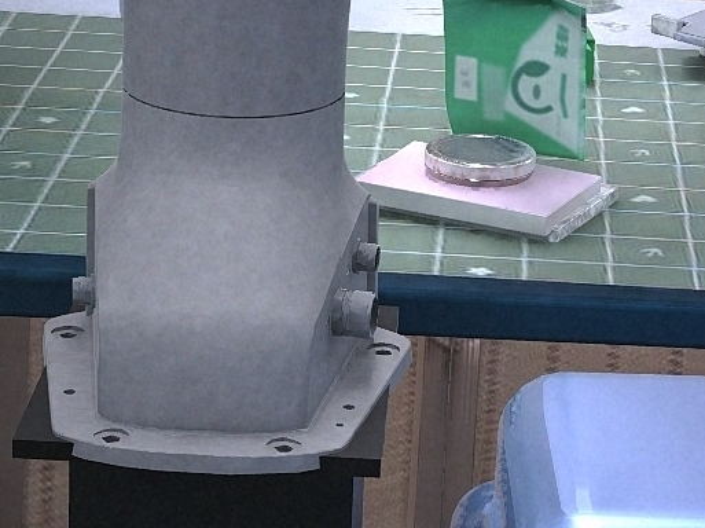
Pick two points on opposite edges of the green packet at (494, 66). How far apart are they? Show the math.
Actual size ≈ 9.0 cm
Opposite edges: (445, 66), (586, 66)
Apparent size = 586 - 445 = 141 px
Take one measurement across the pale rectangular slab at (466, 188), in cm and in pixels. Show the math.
Actual size ≈ 14.1 cm
Opposite edges: (365, 169), (597, 213)
Apparent size = √((597 - 365)² + (213 - 169)²) = 236 px
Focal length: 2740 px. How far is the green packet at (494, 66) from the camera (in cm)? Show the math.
Distance = focal length · actual size / apparent size = 2740 · 9.0 / 141 = 174.9 cm
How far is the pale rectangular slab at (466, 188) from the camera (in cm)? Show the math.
Distance = focal length · actual size / apparent size = 2740 · 14.1 / 236 = 163.7 cm
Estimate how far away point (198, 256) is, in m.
1.280
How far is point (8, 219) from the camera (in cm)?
158.1
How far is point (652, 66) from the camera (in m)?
1.969
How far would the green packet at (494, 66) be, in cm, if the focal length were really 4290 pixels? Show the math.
Distance = focal length · actual size / apparent size = 4290 · 9.0 / 141 = 273.8 cm
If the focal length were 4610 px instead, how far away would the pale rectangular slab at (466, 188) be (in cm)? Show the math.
Distance = focal length · actual size / apparent size = 4610 · 14.1 / 236 = 275.4 cm
